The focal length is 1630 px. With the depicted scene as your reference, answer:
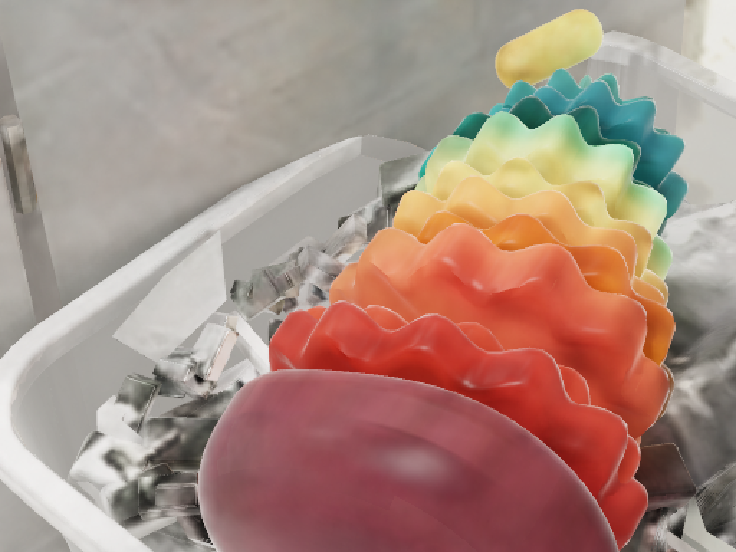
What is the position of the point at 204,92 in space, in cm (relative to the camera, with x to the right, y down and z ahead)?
(-7.3, -8.1, 72.5)

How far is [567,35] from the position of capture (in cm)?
72.5

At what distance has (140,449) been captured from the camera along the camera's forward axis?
26.14 inches

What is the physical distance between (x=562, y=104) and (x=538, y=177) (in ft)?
0.26

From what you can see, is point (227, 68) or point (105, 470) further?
point (227, 68)

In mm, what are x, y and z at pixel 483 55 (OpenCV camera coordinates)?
(58, -111, 819)

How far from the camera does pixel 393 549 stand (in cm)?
49.8

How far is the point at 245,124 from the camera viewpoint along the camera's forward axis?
74.8 cm

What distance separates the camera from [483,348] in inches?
21.04

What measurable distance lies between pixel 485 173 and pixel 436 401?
0.548ft

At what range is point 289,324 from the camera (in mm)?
576

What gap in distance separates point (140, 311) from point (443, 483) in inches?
10.18

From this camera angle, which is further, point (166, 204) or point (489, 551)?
point (166, 204)

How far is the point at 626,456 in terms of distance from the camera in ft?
1.79

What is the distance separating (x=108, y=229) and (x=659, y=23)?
0.34 metres

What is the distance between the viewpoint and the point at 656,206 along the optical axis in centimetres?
63.6

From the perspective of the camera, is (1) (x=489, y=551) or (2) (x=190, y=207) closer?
(1) (x=489, y=551)
